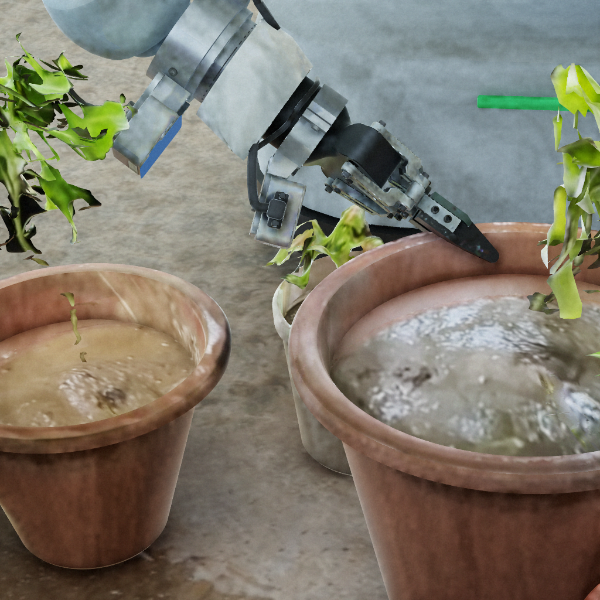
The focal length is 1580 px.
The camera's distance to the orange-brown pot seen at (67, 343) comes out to 112.4cm.
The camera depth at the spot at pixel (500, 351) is 94.8cm.
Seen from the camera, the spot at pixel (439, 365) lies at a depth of 94.4cm.
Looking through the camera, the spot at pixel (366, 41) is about 126.0cm away.
